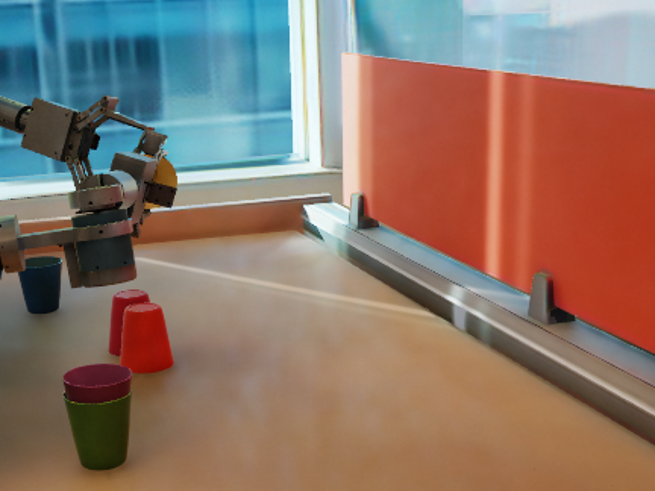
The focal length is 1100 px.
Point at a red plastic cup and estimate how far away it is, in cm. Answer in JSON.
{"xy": [150, 347], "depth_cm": 153.2}
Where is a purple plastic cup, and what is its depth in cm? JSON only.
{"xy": [94, 390], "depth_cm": 119.0}
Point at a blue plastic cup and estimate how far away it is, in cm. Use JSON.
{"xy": [38, 299], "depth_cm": 183.4}
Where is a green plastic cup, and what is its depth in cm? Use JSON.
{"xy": [97, 437], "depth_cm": 120.8}
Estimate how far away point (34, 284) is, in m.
1.824
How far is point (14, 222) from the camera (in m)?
1.145
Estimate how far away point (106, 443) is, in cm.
121.2
